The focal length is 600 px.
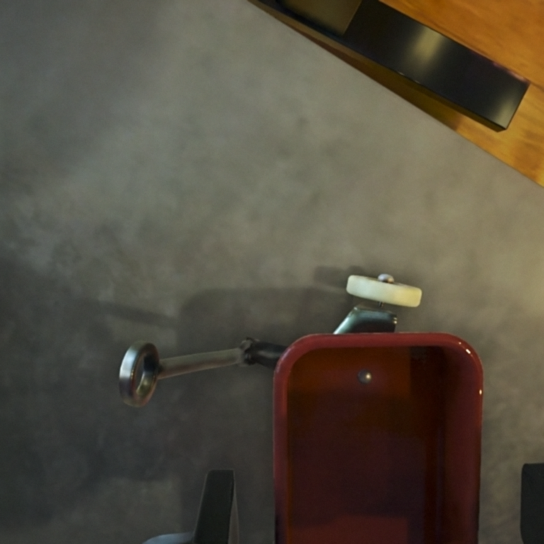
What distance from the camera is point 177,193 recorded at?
0.578 feet

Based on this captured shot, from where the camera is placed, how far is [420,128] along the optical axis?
17.7 cm

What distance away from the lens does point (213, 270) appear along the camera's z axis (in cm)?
17.9

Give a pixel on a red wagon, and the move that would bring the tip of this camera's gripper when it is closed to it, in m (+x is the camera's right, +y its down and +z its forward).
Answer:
(376, 394), offset (0.001, -0.025, -0.004)

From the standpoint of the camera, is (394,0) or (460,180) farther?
(394,0)

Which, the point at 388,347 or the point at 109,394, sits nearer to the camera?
the point at 388,347

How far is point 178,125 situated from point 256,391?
8.3 centimetres

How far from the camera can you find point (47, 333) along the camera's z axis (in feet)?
0.585

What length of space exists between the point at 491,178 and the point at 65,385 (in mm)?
143

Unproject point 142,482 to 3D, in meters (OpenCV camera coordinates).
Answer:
(-0.040, 0.065, 0.184)

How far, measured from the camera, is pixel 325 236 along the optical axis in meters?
0.179

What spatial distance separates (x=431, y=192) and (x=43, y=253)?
0.117m

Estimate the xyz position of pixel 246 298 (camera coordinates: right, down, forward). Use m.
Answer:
(-0.008, 0.008, 0.180)

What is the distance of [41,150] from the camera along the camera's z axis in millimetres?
173

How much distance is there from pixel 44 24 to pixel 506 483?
0.196 metres

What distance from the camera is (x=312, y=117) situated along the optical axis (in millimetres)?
176

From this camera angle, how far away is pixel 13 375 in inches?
7.05
